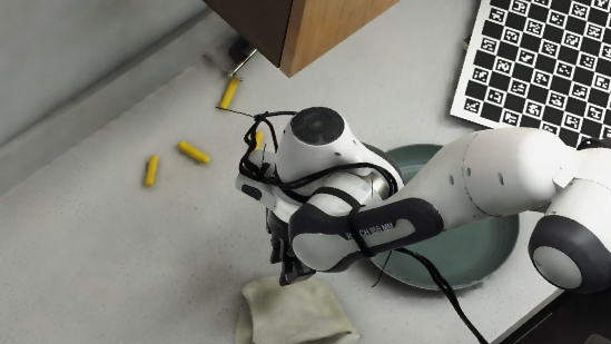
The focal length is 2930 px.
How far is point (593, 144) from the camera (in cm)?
360.7
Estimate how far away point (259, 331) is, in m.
4.042
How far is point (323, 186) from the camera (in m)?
3.810
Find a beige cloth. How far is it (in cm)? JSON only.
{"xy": [299, 327], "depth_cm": 405.0}
